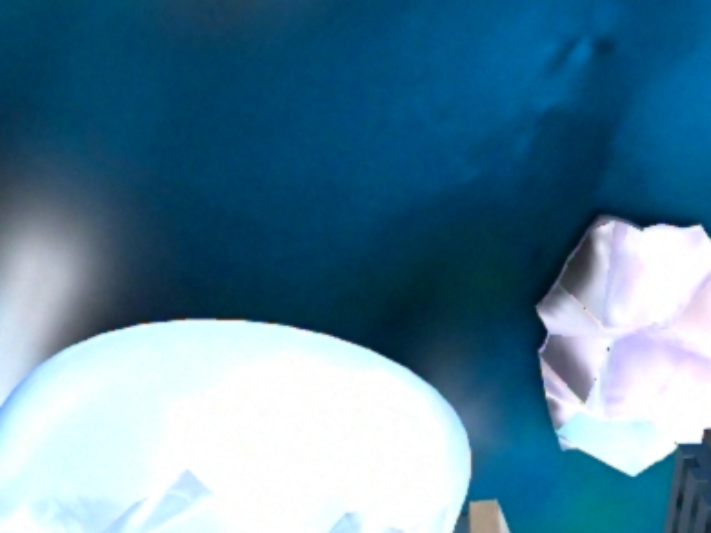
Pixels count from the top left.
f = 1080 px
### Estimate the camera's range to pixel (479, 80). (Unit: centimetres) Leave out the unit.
18.6

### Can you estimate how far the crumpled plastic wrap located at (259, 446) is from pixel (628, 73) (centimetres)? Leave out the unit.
9.8

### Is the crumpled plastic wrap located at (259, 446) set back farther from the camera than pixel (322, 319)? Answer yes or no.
No.

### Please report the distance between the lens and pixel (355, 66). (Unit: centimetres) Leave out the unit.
18.5

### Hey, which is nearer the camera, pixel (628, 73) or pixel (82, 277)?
pixel (628, 73)

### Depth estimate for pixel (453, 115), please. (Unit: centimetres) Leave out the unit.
19.0

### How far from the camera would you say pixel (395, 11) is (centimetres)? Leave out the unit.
17.8

